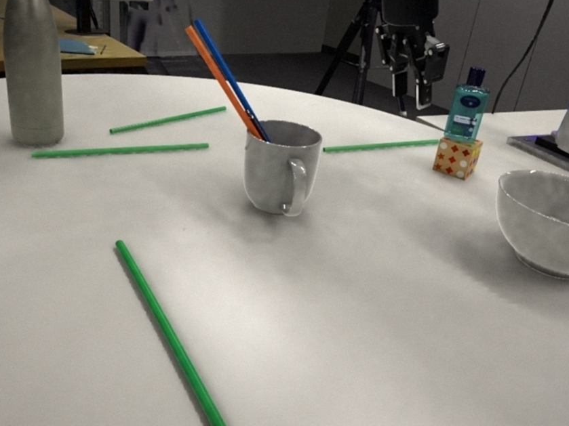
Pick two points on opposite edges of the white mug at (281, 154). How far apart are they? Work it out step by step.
Actual size ≈ 12.3 cm
Opposite edges: (275, 214), (286, 120)
Size in pixels = √((286 − 275)² + (214 − 120)²) = 95 px
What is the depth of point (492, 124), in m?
1.122
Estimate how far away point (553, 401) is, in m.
0.396
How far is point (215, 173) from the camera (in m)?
0.709
